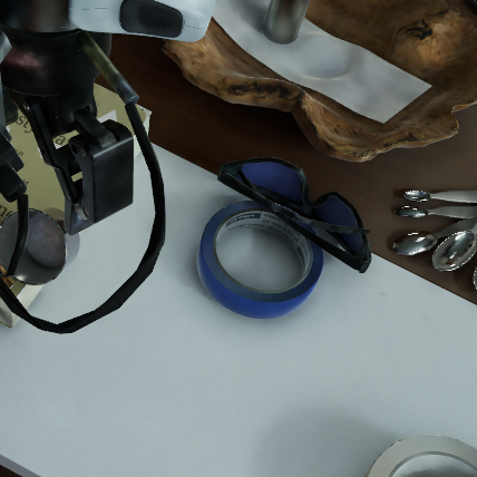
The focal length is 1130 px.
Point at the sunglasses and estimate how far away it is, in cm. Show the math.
Location: (356, 242)
Edges: (238, 160), (369, 246)
Size in pixels = √((369 − 238)² + (246 − 160)²) = 157 px
Physical size ≈ 12.3 cm
Depth = focal length × physical size ÷ size in pixels = 1130 × 12.3 ÷ 157 = 88.5 cm
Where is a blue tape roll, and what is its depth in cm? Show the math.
Location: (215, 230)
Edges: (205, 227), (305, 301)
Size in pixels = √((305 − 205)² + (301 − 227)²) = 124 px
Physical size ≈ 9.4 cm
Depth = focal length × physical size ÷ size in pixels = 1130 × 9.4 ÷ 124 = 85.7 cm
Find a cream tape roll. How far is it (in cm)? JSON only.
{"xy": [427, 458], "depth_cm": 76.6}
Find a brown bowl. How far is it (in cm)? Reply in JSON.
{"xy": [453, 58], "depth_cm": 98.9}
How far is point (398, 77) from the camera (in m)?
0.973
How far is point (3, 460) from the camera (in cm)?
76.0
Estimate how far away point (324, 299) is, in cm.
86.7
